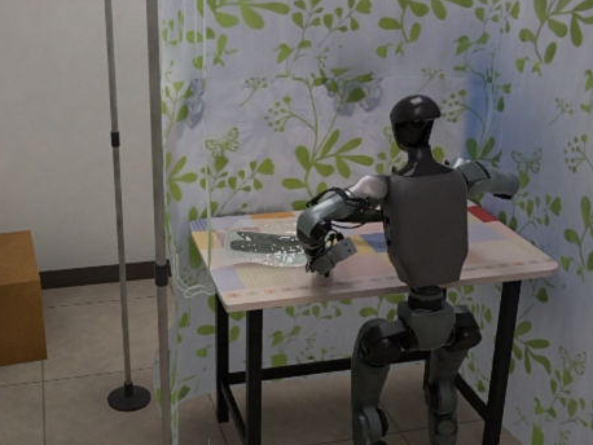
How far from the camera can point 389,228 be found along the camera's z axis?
7.039 ft

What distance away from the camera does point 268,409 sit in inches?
118.03

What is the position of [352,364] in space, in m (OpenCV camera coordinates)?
(0.154, 0.392, 2.316)

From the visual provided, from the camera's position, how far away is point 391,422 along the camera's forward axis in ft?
9.71

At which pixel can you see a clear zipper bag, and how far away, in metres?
[275, 233], 2.434 metres

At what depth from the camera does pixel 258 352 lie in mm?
2327

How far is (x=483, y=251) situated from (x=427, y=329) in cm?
46.0

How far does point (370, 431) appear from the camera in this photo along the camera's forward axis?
2.34 m

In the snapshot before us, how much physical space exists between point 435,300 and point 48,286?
2.24 metres

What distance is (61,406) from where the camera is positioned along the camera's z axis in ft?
9.70

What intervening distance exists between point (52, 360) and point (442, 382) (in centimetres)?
159.8

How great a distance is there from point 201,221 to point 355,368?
723 millimetres

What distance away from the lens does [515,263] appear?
244.8cm

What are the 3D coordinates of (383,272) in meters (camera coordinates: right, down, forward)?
(0.245, 0.140, 2.362)

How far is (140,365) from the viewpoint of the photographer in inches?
127.22
